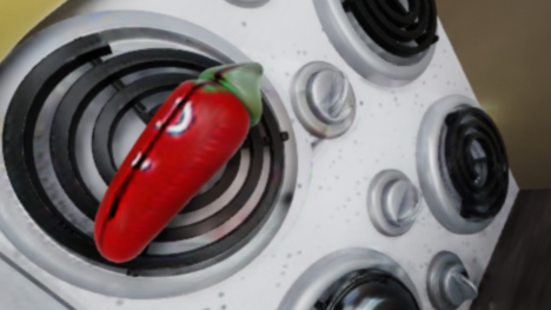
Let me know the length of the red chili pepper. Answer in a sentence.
The longest measurement of the red chili pepper is around 8.7 cm.
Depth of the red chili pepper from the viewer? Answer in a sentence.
The distance from the camera to the red chili pepper comes out to 7.5 cm.
